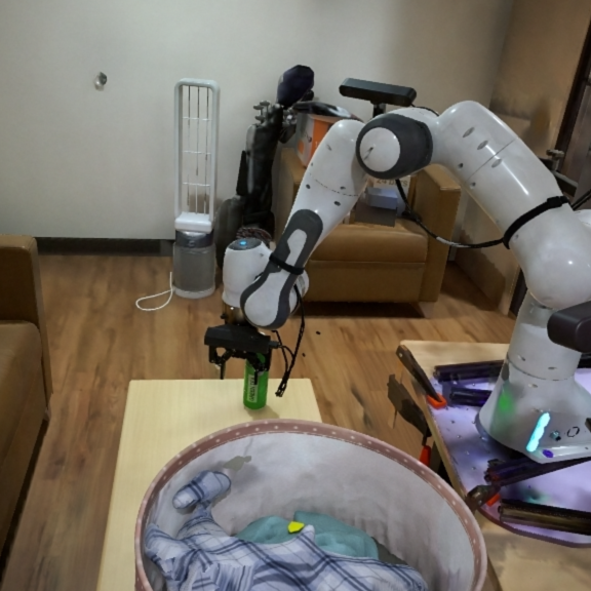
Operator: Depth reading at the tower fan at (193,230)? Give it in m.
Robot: 2.90 m
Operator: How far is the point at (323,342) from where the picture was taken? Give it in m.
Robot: 2.77 m
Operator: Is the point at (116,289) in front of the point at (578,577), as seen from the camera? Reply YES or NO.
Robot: NO
